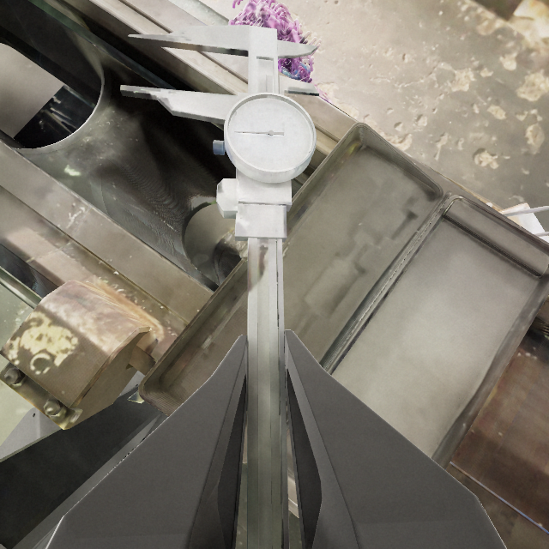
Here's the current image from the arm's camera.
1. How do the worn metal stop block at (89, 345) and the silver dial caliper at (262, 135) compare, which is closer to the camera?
The silver dial caliper.
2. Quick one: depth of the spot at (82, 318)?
22.1 cm.
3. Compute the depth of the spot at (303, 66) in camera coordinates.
62.8 cm.
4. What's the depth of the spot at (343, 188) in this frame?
26.0 cm.
